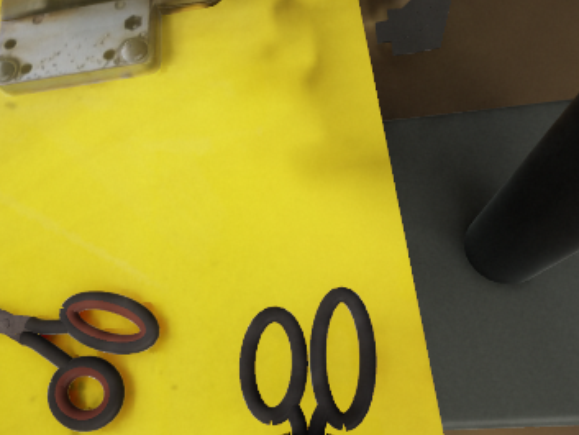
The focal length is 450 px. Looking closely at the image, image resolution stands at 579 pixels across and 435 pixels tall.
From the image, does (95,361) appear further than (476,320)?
No

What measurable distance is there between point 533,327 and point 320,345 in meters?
0.644

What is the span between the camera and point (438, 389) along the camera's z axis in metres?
0.713

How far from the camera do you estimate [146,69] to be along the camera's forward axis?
0.366m

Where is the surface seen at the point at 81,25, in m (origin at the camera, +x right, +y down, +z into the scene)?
(-0.179, -0.164, 0.381)

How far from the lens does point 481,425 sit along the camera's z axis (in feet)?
2.282

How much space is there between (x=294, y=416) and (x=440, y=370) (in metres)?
0.583

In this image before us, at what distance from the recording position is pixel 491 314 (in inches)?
29.38

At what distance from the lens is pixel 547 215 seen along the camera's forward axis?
0.524 m

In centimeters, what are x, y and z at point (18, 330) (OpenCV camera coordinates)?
(-18.6, 7.8, 29.7)

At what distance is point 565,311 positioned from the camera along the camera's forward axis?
2.420ft

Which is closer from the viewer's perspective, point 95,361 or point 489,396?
point 95,361

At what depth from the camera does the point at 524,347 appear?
0.724 meters

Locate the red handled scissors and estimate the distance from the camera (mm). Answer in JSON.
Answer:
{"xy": [91, 337], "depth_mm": 287}

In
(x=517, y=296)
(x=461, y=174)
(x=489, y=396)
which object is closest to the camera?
(x=489, y=396)

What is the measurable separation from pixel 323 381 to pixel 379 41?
1.221m

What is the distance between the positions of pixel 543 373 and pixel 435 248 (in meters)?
0.250

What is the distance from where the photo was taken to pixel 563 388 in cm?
69.8
